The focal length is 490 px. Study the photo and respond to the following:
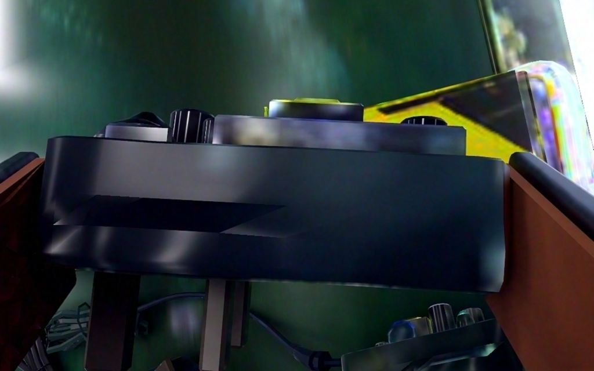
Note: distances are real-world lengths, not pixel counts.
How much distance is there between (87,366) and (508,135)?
167mm

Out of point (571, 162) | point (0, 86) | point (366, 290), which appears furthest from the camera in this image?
point (0, 86)

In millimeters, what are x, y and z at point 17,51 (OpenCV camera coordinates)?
(-232, -112, 412)

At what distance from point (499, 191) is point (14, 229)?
0.233 ft

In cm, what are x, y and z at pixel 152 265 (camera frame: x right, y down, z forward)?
(-1.9, 1.1, 6.6)

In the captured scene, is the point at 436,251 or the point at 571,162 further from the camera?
the point at 571,162

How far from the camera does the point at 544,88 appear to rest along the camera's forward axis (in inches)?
8.43

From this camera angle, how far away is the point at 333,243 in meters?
0.071

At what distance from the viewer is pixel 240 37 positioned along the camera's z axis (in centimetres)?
30.3

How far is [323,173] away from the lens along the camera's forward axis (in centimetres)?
7.2

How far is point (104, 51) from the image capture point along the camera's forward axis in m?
0.361

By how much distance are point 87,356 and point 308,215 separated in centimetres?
5.2

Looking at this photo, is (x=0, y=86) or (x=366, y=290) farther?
(x=0, y=86)

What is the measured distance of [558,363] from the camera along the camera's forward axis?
6.4cm

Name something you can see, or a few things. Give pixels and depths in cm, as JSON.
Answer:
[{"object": "black module", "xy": [262, 213], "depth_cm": 6.9}]

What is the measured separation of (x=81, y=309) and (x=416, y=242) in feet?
1.088

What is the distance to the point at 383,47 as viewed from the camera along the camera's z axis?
258 mm

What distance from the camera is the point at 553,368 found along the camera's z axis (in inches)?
2.55
